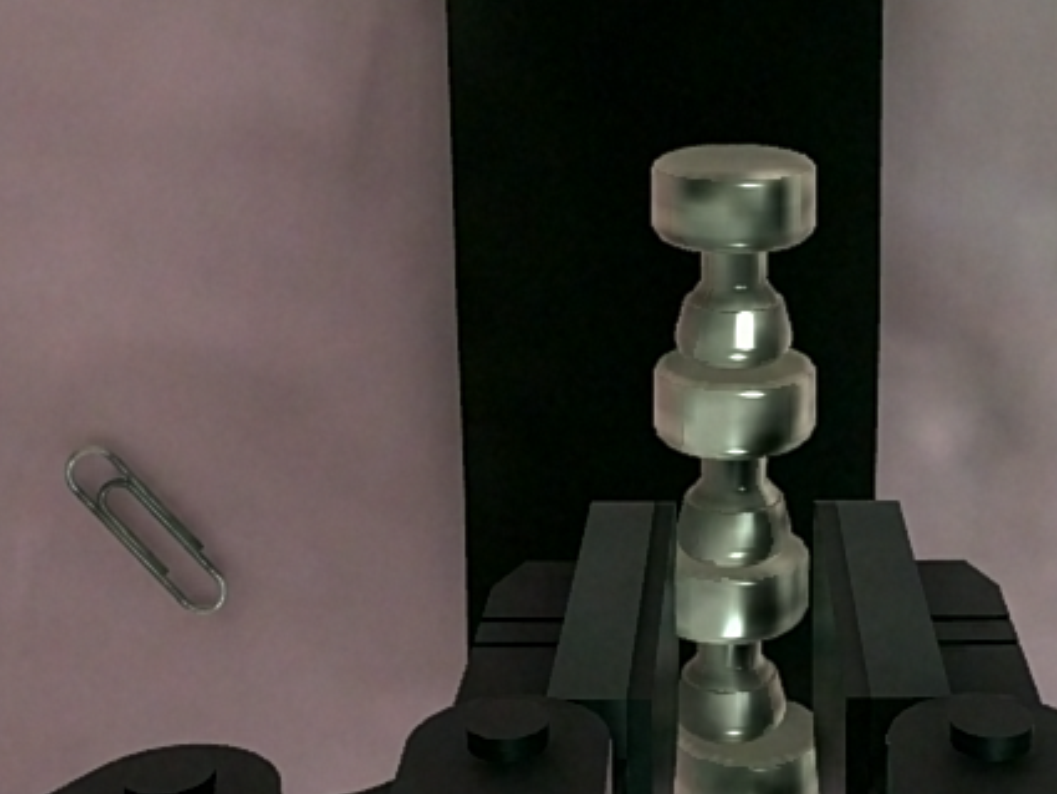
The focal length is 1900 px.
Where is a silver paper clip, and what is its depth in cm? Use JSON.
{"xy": [135, 541], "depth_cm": 25.3}
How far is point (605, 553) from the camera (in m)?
0.141
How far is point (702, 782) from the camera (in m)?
0.155
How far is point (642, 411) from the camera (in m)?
0.211
